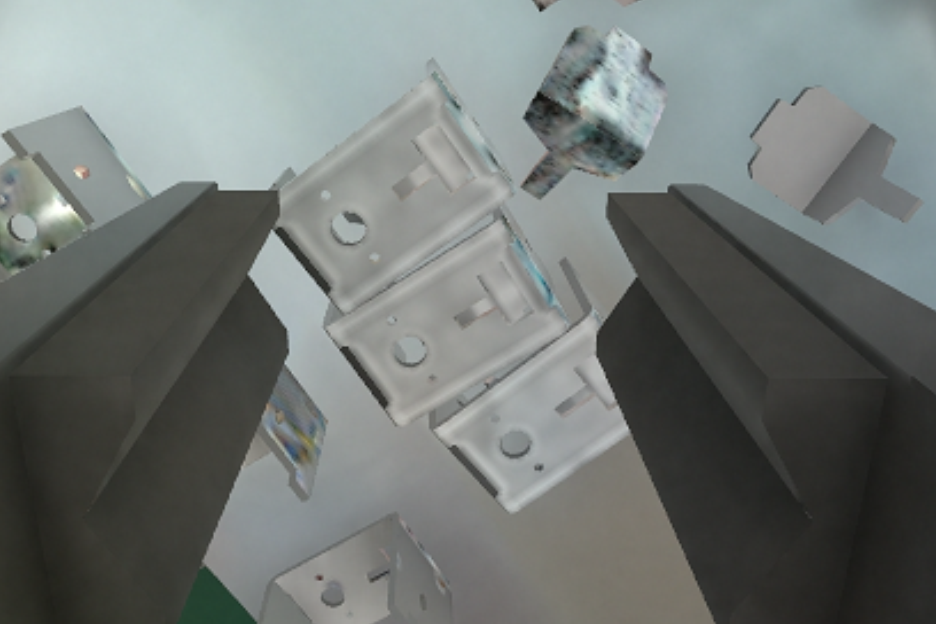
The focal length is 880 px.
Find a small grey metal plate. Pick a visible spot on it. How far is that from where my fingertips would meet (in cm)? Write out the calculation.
Where the fingertips would meet: pixel (442, 273), depth: about 11.0 cm
Small grey metal plate: pixel (838, 175), depth: about 16.0 cm
Forward = object depth - fingertip depth = 16.0 - 11.0 = 5.0 cm
Right of the fingertips: about 7.2 cm
Down from the fingertips: about -2.2 cm
Total distance = sqrt(forward^2 + right^2 + down^2) = sqrt(5.0^2 + 7.2^2 + (-2.2)^2) = 9.0 cm
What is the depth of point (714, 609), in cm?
6.5
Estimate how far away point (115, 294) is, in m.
0.07
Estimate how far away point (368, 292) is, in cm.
13.7
